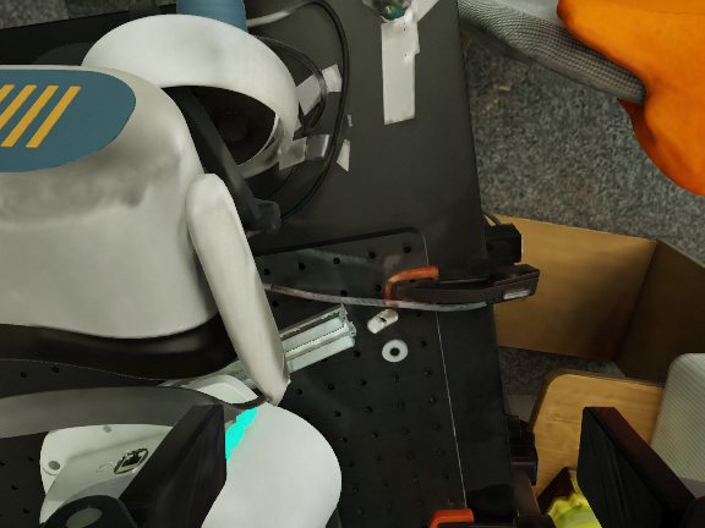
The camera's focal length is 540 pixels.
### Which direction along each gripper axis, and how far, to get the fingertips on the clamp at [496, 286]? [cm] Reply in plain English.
Measured from the fingertips in the tool frame, the clamp at [496, 286] lies 6.7 centimetres right, 2.4 centimetres down and 21.7 centimetres forward.

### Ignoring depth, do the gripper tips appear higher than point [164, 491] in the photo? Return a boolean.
True.

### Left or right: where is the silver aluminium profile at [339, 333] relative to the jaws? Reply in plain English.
In this image, the silver aluminium profile at [339, 333] sits on the gripper's left.

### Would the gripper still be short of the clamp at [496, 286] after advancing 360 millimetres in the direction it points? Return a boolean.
False

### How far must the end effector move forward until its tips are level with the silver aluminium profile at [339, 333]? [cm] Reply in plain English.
Depth-wise, along the approach, the silver aluminium profile at [339, 333] lies in front of the fingers by 23.4 centimetres.

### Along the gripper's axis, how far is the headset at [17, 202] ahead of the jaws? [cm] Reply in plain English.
The forward distance from the fingertips along the tool axis to the headset at [17, 202] is 1.8 centimetres.

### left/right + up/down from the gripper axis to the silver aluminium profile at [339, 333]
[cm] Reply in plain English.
In the tool frame, pointing the fingers straight at the silver aluminium profile at [339, 333] calls for a shift of 3.9 centimetres left and 6.3 centimetres down.

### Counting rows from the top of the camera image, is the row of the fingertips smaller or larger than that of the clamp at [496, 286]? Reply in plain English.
The row number is larger for the fingertips.

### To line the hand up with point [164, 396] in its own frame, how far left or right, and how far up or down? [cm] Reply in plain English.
In the gripper frame, pointing the fingers straight at point [164, 396] calls for a shift of 12.1 centimetres left and 5.9 centimetres down.

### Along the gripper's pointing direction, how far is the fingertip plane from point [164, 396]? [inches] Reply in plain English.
The gripper's remaining advance to be level with point [164, 396] is 5.1 inches.

